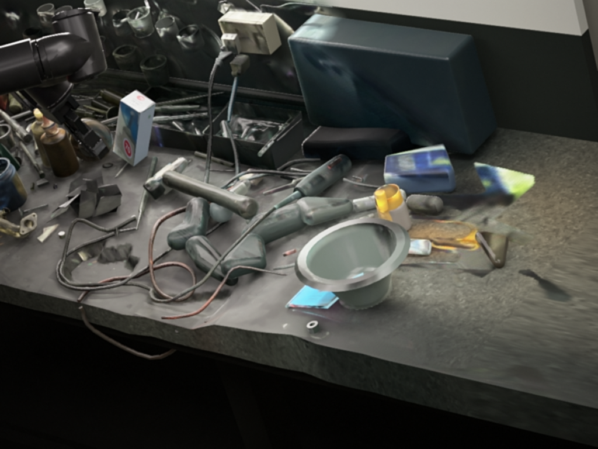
how far away is the blue carton at (435, 166) from the camera in this shot
Measure in meters. 4.27 metres
Work out how far the black angular sheet at (91, 191) is from the camera's viewpoint. Measure in meters. 4.61 metres
Please determine how far apart the point at (162, 120) and the hammer at (228, 200) are. Measure in meters. 0.48 metres
Any idea how far the dark blue tool case at (444, 100) is from the blue carton at (435, 166) (meters)? 0.13 metres
depth from camera for the grey metal basin at (329, 261)
Measure in meters. 4.09 metres
